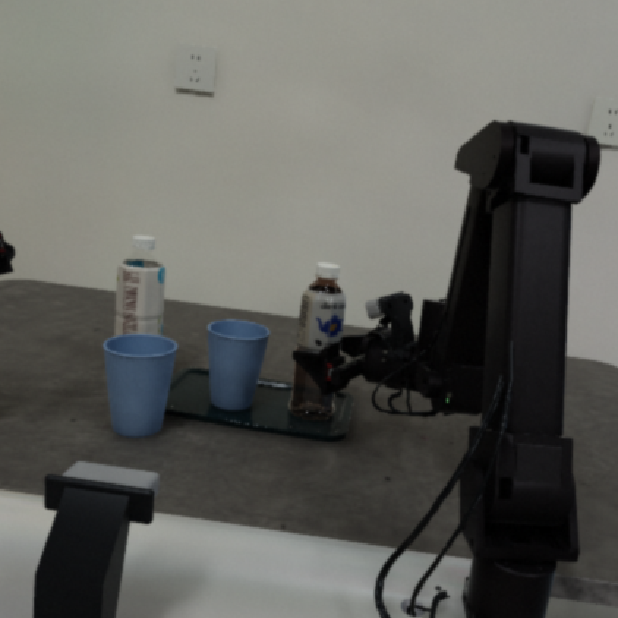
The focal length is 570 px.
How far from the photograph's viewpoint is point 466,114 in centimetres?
115.9

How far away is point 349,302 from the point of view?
4.181 feet

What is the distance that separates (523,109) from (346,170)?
0.386m

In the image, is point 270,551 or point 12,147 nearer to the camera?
point 270,551

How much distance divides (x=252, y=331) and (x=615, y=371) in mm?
816

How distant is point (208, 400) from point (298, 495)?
24.3 cm

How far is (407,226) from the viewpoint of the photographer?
4.010ft

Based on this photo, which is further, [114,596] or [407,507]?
[407,507]

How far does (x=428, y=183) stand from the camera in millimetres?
1198

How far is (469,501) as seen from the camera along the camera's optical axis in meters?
0.426

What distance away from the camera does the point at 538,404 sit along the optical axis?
0.420 meters

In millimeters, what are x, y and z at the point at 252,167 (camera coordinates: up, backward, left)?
(304, -1239, 119)

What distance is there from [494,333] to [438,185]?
2.652ft

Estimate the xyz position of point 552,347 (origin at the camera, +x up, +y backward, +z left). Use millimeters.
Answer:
(-30, -426, -188)

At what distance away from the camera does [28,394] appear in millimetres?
774

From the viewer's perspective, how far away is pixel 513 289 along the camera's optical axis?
16.93 inches

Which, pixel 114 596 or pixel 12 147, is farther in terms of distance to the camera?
pixel 12 147
